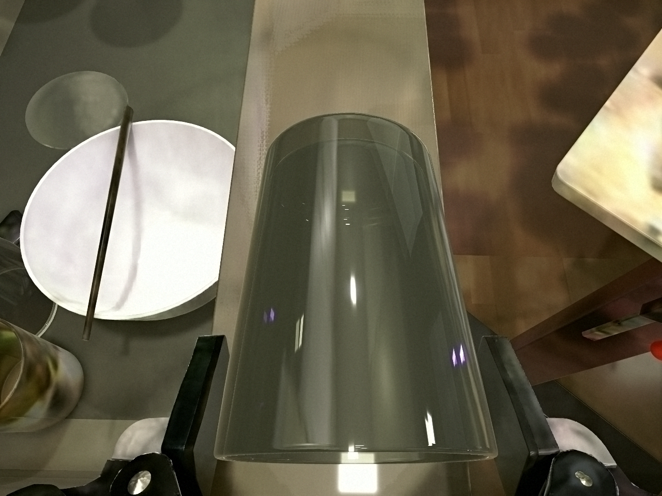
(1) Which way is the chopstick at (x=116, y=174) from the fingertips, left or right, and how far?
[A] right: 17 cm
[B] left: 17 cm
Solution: B
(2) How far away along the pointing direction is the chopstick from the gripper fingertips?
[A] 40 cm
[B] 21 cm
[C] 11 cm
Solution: B
